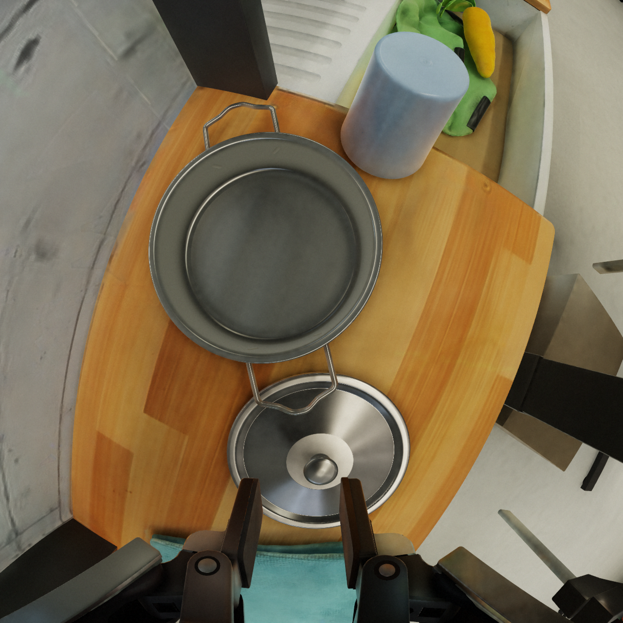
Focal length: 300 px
horizontal and vertical gripper correction for the cooking pot @ (263,208) (millimeters; count right and up as positive) = [-20, +115]
end effector lateral offset to the spot at (343,11) (millimeters; use signs: + is right) = +27
wrist image vertical delta from the gripper axis to the orange-yellow toy vegetable @ (475,21) (millimeters; count up as positive) = +367
fingertips → the spot at (207,495) (millimeters) = 83
the orange-yellow toy vegetable @ (475,21) horizontal side vs hand = right
move to the spot at (296,515) in tool frame (millimeters; use signs: + is right and up and forward) = [-5, -53, +39]
